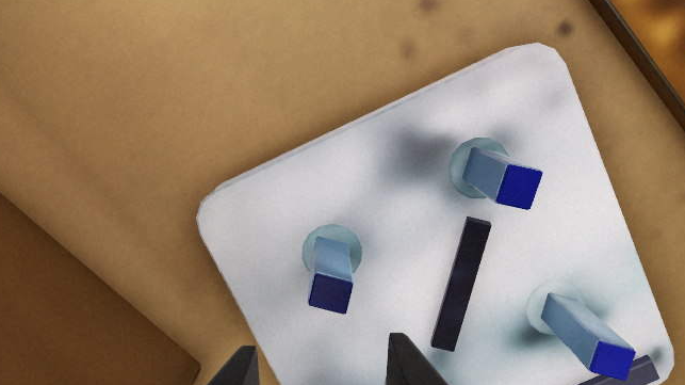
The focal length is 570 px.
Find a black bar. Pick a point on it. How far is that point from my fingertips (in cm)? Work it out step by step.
Where the fingertips would meet: at (322, 363), depth ≈ 11.2 cm
Black bar: at (460, 295), depth ≈ 21.3 cm
Ahead = object depth - fingertip depth = 21.3 - 11.2 = 10.1 cm
Right of the fingertips ≈ 5.1 cm
Down from the fingertips ≈ 0.4 cm
Straight-line distance = √(ahead² + right² + down²) = √(10.1² + 5.1² + 0.4²) = 11.3 cm
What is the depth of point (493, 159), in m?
0.178
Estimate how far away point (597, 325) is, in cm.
19.1
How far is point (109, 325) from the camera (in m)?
0.219
